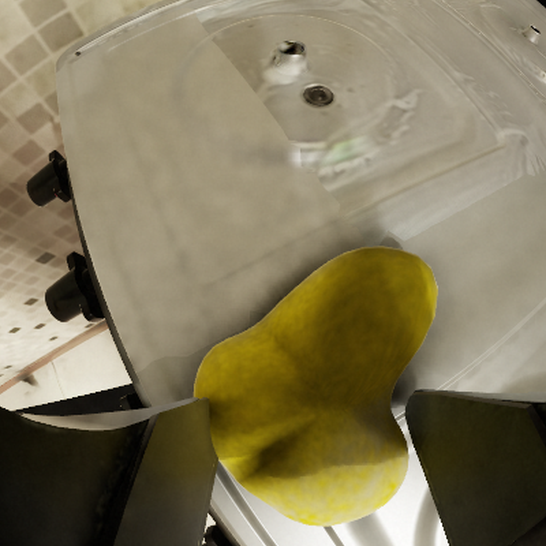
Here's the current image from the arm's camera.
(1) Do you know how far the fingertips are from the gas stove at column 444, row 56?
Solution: 20.5 centimeters
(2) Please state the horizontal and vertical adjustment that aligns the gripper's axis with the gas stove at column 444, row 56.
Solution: right 9.0 centimeters, then up 13.9 centimeters
